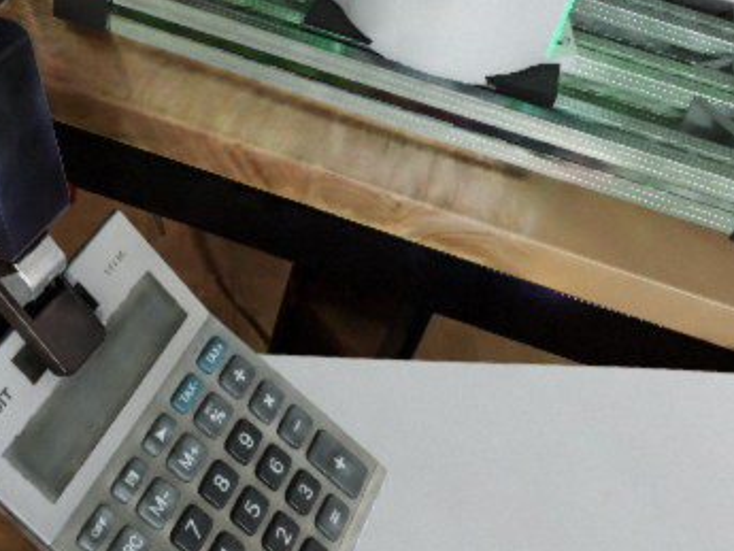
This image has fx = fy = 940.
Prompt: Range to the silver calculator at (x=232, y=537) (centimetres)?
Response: 29.8

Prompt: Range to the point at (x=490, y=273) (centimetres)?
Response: 61.4

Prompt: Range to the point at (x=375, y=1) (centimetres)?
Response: 60.5

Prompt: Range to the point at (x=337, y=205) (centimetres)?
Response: 58.8

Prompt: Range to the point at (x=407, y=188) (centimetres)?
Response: 58.1

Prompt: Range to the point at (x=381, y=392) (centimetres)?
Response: 48.9

